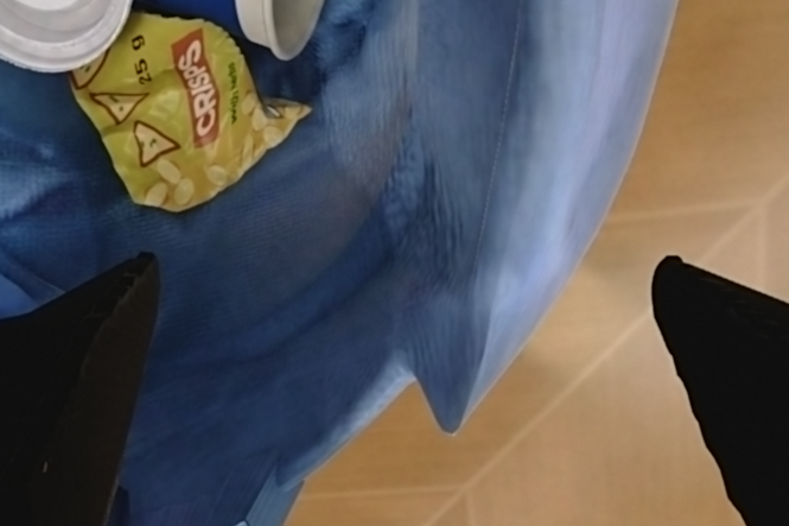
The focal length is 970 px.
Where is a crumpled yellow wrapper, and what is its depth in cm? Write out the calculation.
Pixel: (183, 151)
Endpoints: (114, 165), (236, 45)
Apparent size = √((236 - 114)² + (165 - 45)²) = 171 px
True size ≈ 6.1 cm
Distance from the camera = focal length × true size / apparent size = 970 × 6.1 / 171 = 34.6 cm
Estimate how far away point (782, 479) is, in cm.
9.4
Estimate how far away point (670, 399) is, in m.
0.459
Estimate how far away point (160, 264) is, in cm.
33.6
